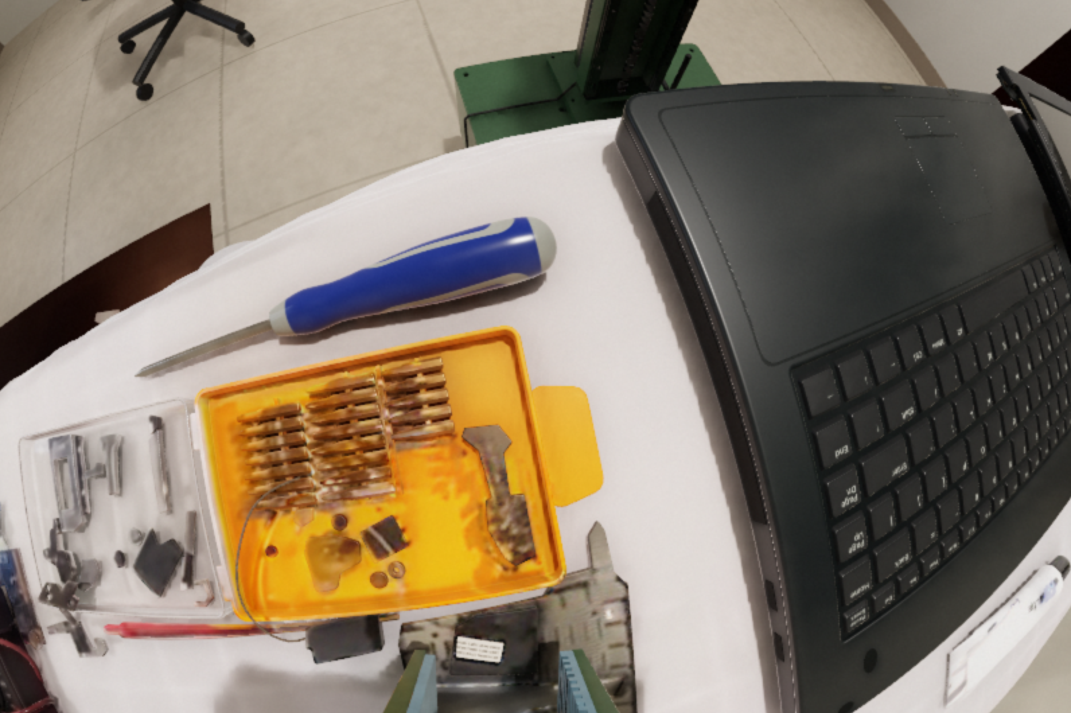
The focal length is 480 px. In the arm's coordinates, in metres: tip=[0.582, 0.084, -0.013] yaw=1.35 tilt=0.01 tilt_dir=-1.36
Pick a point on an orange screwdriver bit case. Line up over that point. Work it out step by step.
Orange screwdriver bit case: pixel (238, 432)
Spot straight below the gripper: (498, 658)
Gap right in the image ≈ -0.096 m
Gap up in the image ≈ 0.079 m
Image right, in the arm's axes = (cos(yaw), sin(yaw)) = (cos(1.35), sin(1.35)) = (0.219, 0.976)
Image up, in the arm's axes = (-sin(yaw), cos(yaw)) = (-0.976, 0.219)
Move = gap right * image right + gap up * image up = -0.096 * (0.219, 0.976) + 0.079 * (-0.976, 0.219) = (-0.098, -0.076) m
New position = tip + move = (0.582, 0.084) + (-0.098, -0.076) = (0.484, 0.008) m
Distance to move = sqrt((-0.098)^2 + (-0.076)^2) = 0.124 m
Lined up before the move (within 0.02 m)? 0.124 >= 0.02, so no
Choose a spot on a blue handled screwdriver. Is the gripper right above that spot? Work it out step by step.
Blue handled screwdriver: pixel (451, 272)
Spot straight below the gripper: (498, 658)
Gap right in the image ≈ -0.015 m
Gap up in the image ≈ 0.132 m
Image right, in the arm's axes = (cos(yaw), sin(yaw)) = (cos(1.35), sin(1.35)) = (0.219, 0.976)
Image up, in the arm's axes = (-sin(yaw), cos(yaw)) = (-0.976, 0.219)
Move = gap right * image right + gap up * image up = -0.015 * (0.219, 0.976) + 0.132 * (-0.976, 0.219) = (-0.132, 0.014) m
New position = tip + move = (0.582, 0.084) + (-0.132, 0.014) = (0.450, 0.098) m
Distance to move = sqrt((-0.132)^2 + 0.014^2) = 0.133 m
Lined up (within 0.02 m)? 0.133 >= 0.02, so no
